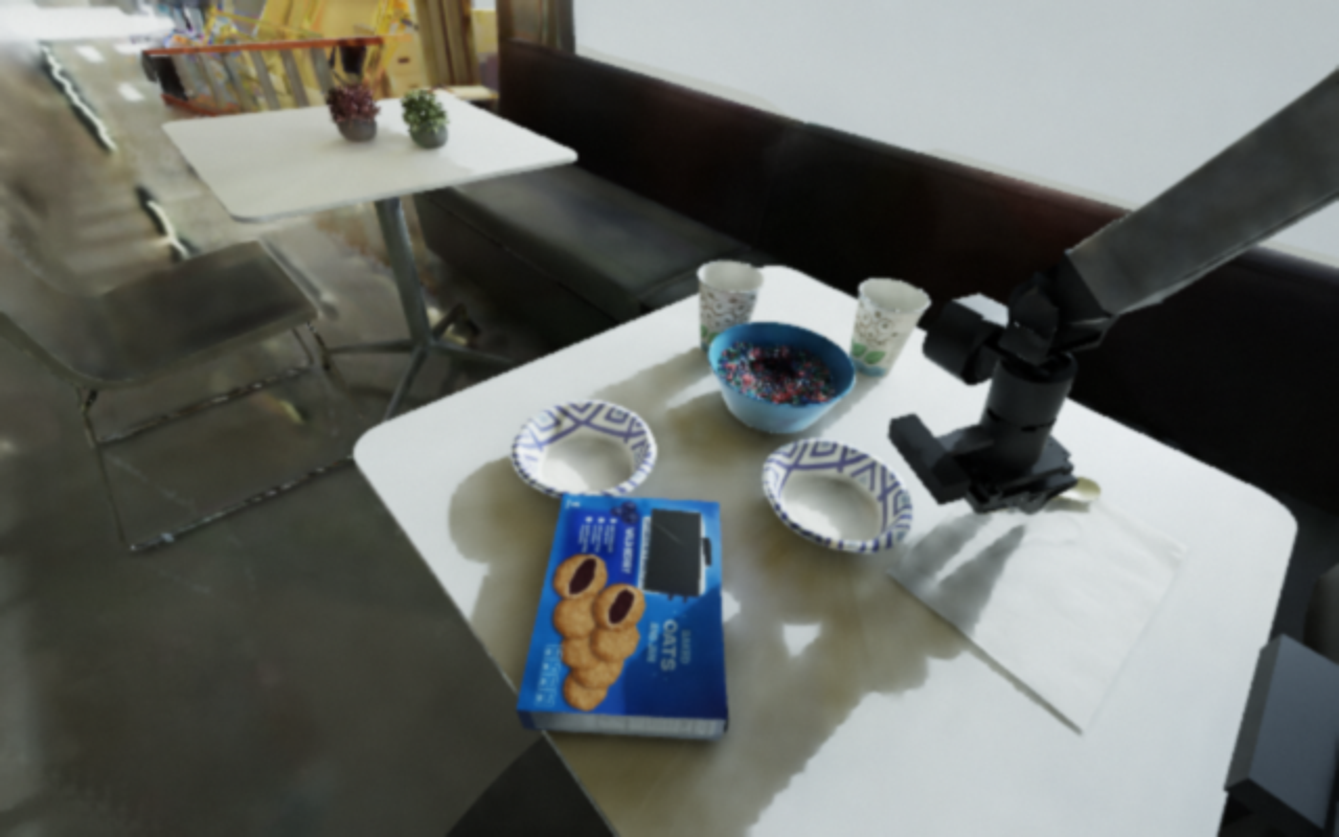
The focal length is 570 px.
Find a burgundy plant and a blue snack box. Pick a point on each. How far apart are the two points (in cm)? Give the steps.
Burgundy plant: at (352, 118), depth ≈ 137.2 cm
Blue snack box: at (643, 603), depth ≈ 45.4 cm
Difference across the image ≈ 114.4 cm
Depth difference = 137.2 - 45.4 = 91.8 cm
Total distance = √(difference across the image² + depth difference²) = √(114.4² + 91.8²) = 146.7 cm
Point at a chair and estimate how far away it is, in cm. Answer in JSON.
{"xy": [124, 323], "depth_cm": 136.2}
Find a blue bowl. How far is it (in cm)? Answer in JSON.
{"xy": [779, 421], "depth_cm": 65.2}
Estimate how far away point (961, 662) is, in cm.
47.8
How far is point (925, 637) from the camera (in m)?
0.494
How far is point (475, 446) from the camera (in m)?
0.634
